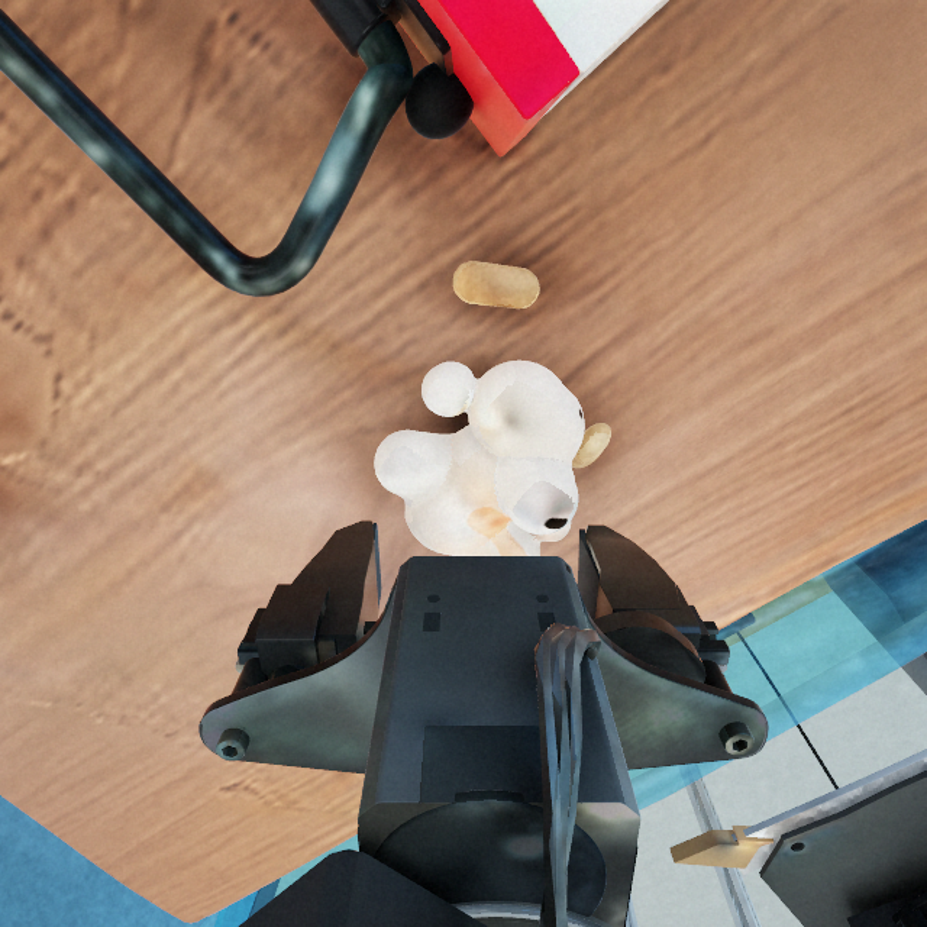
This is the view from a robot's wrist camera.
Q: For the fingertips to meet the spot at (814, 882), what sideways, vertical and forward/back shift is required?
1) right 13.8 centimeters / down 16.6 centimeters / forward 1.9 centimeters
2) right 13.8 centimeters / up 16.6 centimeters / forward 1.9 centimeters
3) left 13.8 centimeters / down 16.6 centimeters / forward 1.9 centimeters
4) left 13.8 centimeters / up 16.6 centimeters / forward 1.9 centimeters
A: 1) right 13.8 centimeters / down 16.6 centimeters / forward 1.9 centimeters
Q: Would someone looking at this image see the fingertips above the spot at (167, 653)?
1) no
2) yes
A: 2) yes
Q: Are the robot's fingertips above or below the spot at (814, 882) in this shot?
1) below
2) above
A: 2) above
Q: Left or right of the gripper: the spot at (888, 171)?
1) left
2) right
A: 2) right
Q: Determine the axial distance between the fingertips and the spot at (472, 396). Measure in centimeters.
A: 0.6 centimeters.
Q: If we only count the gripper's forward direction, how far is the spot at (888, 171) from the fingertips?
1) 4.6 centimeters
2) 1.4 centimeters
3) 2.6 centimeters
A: 3) 2.6 centimeters
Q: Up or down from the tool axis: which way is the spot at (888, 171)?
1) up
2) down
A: 1) up
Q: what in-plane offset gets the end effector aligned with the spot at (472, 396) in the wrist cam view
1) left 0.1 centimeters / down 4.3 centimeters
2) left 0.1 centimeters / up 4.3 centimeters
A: 2) left 0.1 centimeters / up 4.3 centimeters
